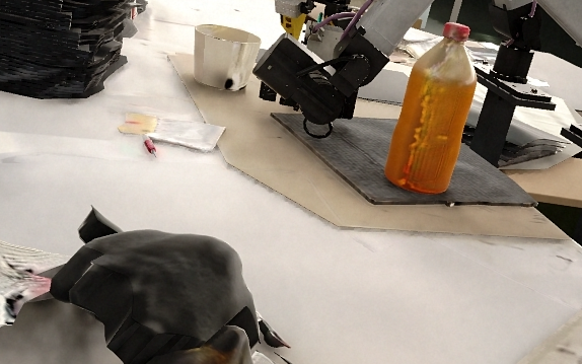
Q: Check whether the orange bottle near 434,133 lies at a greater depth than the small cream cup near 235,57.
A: nope
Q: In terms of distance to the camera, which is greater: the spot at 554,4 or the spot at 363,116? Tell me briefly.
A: The spot at 363,116 is the farther one.
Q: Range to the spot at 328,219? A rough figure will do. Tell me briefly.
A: That's 93 centimeters.
